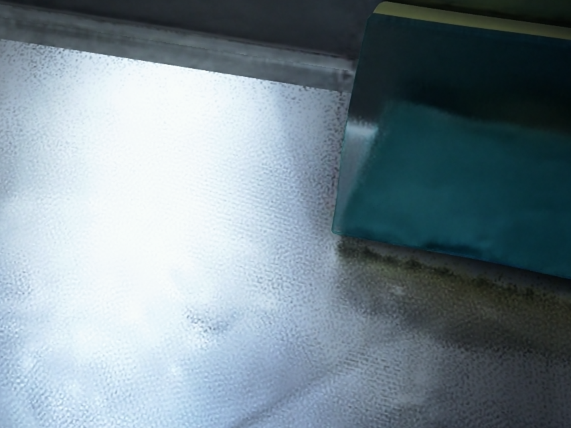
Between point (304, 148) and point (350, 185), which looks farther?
point (304, 148)

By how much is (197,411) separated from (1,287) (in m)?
0.08

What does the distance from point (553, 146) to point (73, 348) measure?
171 mm

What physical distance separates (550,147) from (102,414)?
16.9 centimetres

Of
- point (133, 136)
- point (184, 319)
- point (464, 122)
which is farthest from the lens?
point (133, 136)

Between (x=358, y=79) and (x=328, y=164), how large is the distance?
1.92 inches

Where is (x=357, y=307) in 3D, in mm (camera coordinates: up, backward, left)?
(-32, -315, -24)

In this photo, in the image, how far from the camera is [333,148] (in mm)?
332

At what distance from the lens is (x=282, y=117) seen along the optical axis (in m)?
0.34

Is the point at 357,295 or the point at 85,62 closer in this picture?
the point at 357,295

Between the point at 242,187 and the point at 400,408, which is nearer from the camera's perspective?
the point at 400,408

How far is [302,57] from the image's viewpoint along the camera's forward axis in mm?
339

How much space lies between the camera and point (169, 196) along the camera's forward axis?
1.080 feet

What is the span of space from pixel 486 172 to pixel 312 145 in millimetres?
67

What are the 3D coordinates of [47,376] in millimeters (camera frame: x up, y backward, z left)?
(-55, -312, 80)

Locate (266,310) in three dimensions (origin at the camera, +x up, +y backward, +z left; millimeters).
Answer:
(-33, -315, 6)

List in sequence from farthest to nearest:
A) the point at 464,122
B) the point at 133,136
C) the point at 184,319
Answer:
the point at 133,136, the point at 184,319, the point at 464,122

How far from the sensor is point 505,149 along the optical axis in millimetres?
292

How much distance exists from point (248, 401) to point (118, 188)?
8.9cm

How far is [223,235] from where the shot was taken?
0.32 metres

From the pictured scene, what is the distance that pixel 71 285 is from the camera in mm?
321

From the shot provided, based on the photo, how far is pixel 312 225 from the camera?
1.063 feet

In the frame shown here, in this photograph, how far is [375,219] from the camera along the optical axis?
307 millimetres
